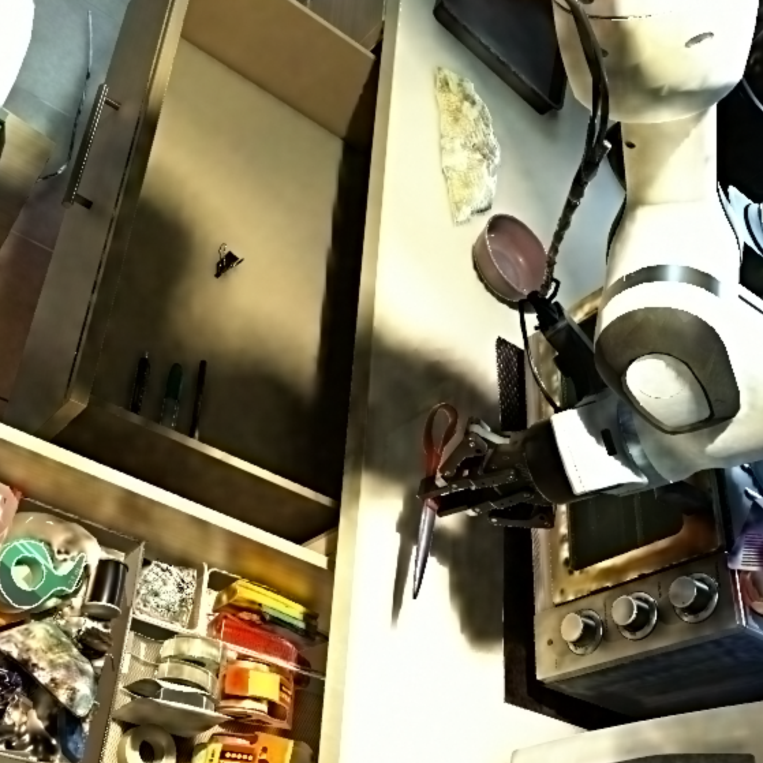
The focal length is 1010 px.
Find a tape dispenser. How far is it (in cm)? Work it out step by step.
Position in the image: (27, 552)
Endpoints: (24, 609), (43, 544)
Size in the image = √((43 - 24)² + (609 - 544)²) = 68 px
True size ≈ 6.1 cm
Distance from the camera = focal length · true size / size in the image = 1010 · 6.1 / 68 = 90.6 cm
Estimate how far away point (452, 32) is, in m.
1.452
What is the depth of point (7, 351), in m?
1.905
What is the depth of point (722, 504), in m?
0.892
